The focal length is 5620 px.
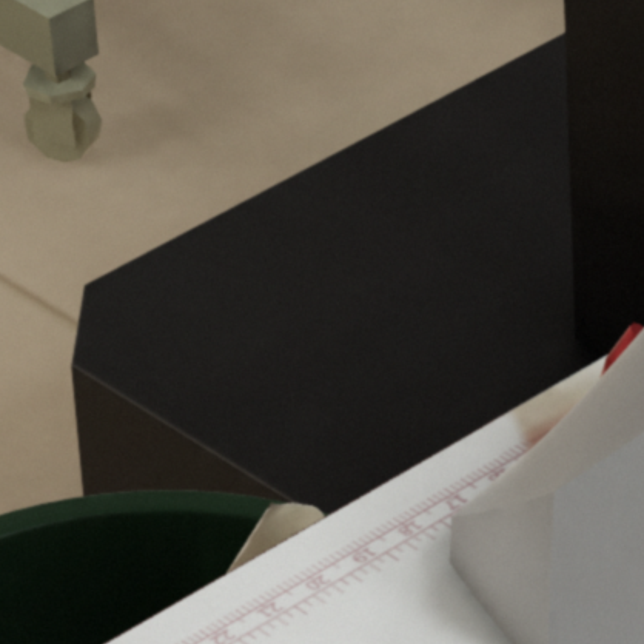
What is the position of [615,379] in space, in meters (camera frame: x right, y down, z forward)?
(0.121, 0.024, 2.320)

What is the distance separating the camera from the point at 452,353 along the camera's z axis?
133.71 inches

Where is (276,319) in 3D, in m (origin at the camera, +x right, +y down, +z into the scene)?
(-0.028, -0.001, 3.436)

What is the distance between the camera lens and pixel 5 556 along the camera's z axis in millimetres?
2737

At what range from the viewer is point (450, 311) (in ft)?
11.264

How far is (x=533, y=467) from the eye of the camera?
7.634 feet

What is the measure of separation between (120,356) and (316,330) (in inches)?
4.74

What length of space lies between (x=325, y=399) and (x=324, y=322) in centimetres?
8.2

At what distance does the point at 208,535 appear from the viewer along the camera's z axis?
9.008 ft

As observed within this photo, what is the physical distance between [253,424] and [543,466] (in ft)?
3.405

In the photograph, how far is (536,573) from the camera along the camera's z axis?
2296 mm

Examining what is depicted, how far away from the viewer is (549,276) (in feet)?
11.351

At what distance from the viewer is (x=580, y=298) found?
338.2cm

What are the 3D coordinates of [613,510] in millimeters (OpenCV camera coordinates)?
(117, 76, 2264)

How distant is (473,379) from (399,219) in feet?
0.604

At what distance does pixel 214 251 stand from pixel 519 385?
0.804 ft

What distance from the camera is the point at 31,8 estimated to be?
3.964 m
